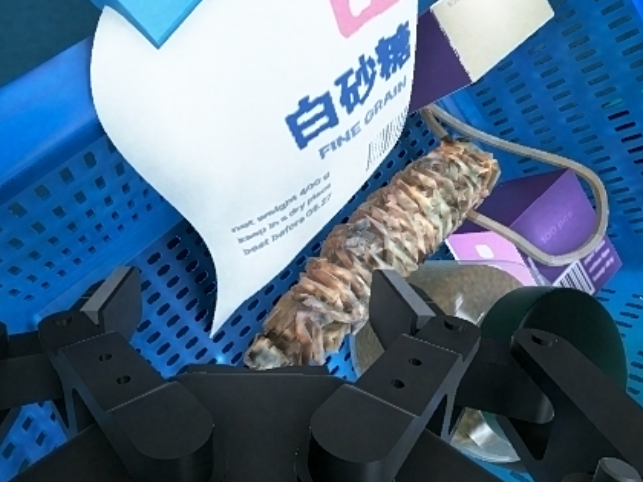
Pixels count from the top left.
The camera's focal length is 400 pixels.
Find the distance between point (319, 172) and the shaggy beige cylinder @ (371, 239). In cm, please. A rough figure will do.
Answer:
My estimate is 7 centimetres.
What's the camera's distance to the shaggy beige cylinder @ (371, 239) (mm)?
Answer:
It's 201 millimetres away.
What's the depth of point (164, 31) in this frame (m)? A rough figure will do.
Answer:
Its depth is about 0.08 metres.
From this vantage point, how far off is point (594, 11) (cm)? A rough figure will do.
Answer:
22 centimetres from the camera.
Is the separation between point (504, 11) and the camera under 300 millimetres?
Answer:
yes
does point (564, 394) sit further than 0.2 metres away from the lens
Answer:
no
